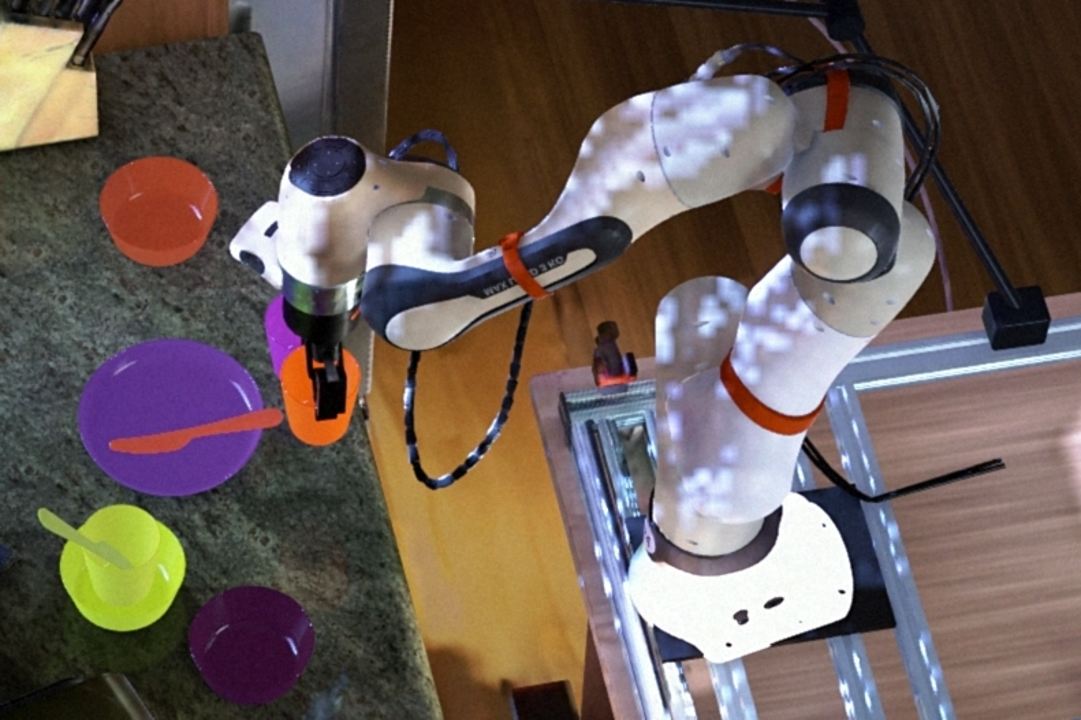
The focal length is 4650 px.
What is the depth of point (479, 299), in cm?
417.1
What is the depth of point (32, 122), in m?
4.792
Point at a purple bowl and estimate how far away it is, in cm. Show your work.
Pixel: (264, 625)
Edges: (199, 670), (307, 616)
Size in the image = sqrt((307 - 199)^2 + (670 - 616)^2) = 121 px
Real size: about 11.6 cm
Distance = focal length * real size / size in the image = 4650 * 11.6 / 121 = 445.8 cm
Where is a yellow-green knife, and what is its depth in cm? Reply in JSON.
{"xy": [73, 534], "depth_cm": 443.4}
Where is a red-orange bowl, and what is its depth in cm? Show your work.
Pixel: (142, 208)
Edges: (101, 211), (217, 211)
Size in the image = 217 - 101 = 116 px
Real size: about 11.8 cm
Distance = focal length * real size / size in the image = 4650 * 11.8 / 116 = 473.0 cm
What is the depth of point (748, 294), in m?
4.445
